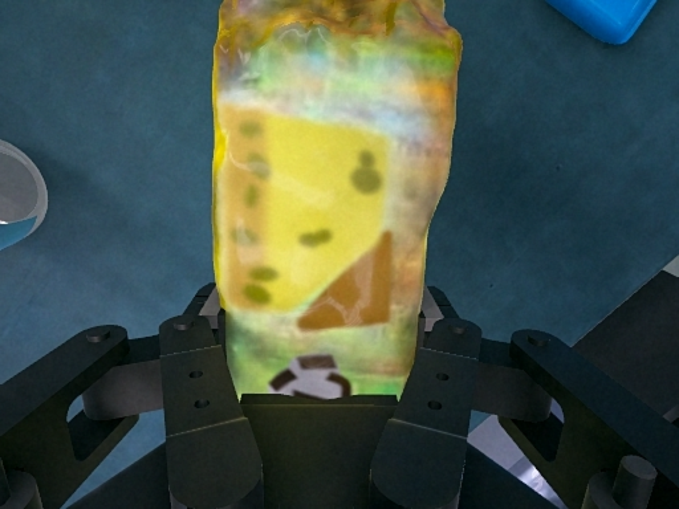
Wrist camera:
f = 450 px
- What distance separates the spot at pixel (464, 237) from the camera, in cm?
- Looks like 26.5 cm.
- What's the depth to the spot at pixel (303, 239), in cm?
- Close to 11.2 cm.
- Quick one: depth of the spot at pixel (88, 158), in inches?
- It's about 9.5 in away.
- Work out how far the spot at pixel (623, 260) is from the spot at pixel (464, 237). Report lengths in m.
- approx 0.100 m
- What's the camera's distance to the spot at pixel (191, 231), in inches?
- It's about 10.2 in away.
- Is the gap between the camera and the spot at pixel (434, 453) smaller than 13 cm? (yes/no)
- yes
